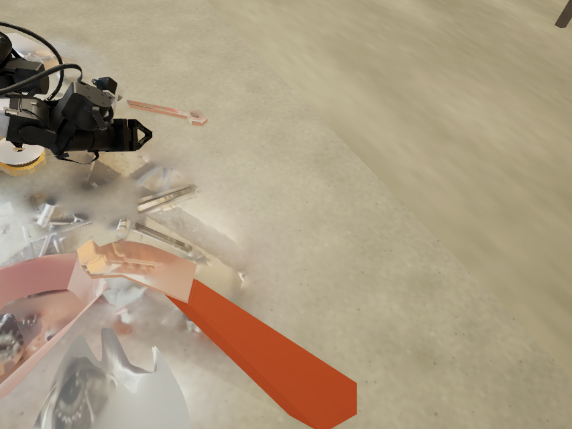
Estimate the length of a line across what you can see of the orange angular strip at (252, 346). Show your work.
Physical size: about 60.1 cm
Endpoints: (105, 244), (353, 416)
Size in pixels = sqrt((353 - 105)^2 + (416 - 244)^2) = 302 px
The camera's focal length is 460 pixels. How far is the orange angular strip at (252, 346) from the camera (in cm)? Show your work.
Distance = focal length * physical size / size in pixels = 460 * 60.1 / 302 = 91.5 cm
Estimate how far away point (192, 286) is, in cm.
92.2
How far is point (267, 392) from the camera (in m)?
0.867
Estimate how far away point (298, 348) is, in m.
0.919
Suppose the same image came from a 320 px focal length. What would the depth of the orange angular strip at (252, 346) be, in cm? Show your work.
Distance = focal length * physical size / size in pixels = 320 * 60.1 / 302 = 63.7 cm
